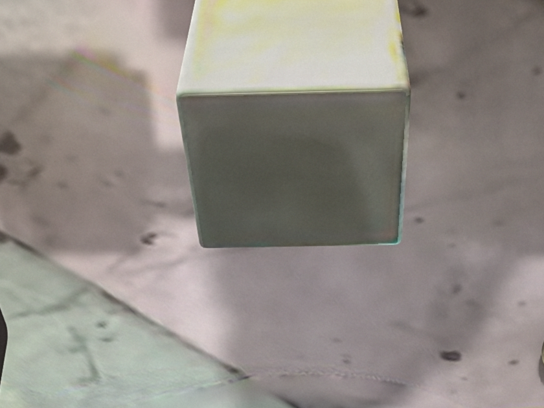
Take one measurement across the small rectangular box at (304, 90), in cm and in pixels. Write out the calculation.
Actual size ≈ 3.6 cm
Edges: (176, 90), (410, 90)
Size in the image = 410 - 176 = 234 px
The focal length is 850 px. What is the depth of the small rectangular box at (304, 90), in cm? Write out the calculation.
Distance = focal length · actual size / size in the image = 850 · 3.6 / 234 = 13.1 cm
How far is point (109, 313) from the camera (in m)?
0.277
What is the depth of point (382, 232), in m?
0.150
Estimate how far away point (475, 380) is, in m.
0.301
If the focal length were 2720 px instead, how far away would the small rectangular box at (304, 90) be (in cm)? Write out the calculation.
Distance = focal length · actual size / size in the image = 2720 · 3.6 / 234 = 41.8 cm
